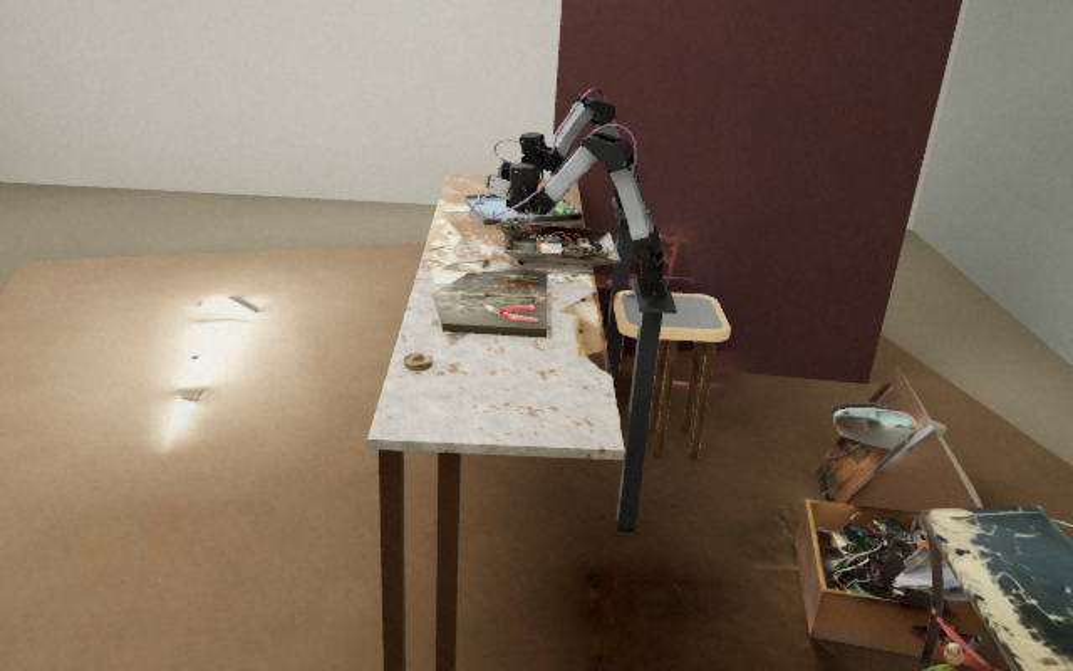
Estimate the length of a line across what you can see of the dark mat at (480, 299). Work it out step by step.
Real size ≈ 30.2 cm
Edge pixels: (432, 297), (546, 304)
Size in the image = sqrt((546 - 432)^2 + (304 - 297)^2) = 114 px
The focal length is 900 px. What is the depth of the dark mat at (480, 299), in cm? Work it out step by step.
Depth = focal length * real size / size in the image = 900 * 30.2 / 114 = 238.4 cm
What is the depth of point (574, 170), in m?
2.423
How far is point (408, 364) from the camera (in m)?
2.048
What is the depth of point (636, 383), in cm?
260.9
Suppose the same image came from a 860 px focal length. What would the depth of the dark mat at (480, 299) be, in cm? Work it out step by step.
Depth = focal length * real size / size in the image = 860 * 30.2 / 114 = 227.8 cm
